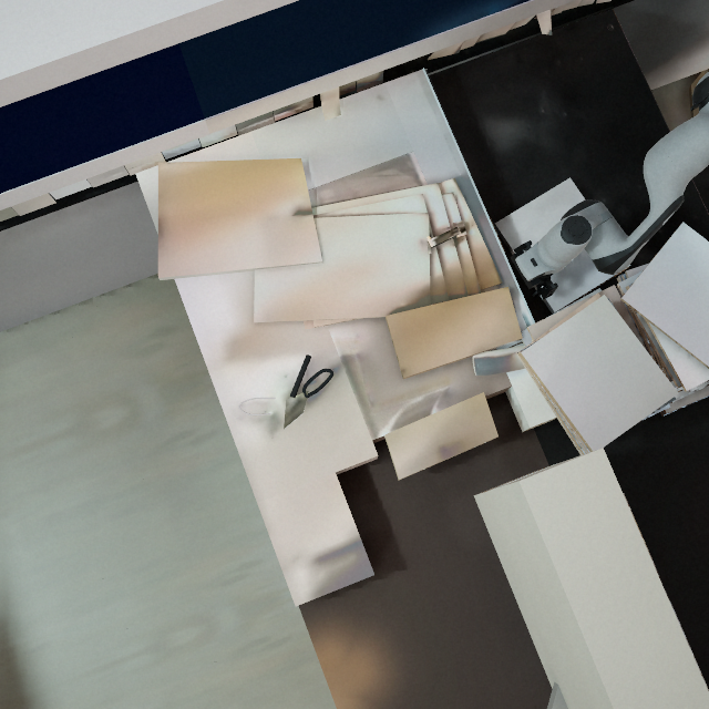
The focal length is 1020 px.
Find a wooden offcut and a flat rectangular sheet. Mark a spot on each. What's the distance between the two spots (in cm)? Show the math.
Wooden offcut: pixel (417, 330), depth: about 249.7 cm
Flat rectangular sheet: pixel (383, 253), depth: about 253.7 cm
Offset across the image: about 21.0 cm
Depth offset = 253.7 - 249.7 = 4.0 cm
Straight-line distance = sqrt(offset across the image^2 + depth offset^2) = sqrt(21.0^2 + 4.0^2) = 21.4 cm
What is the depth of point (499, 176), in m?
2.708
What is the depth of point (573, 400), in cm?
227.8
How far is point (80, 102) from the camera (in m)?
2.186
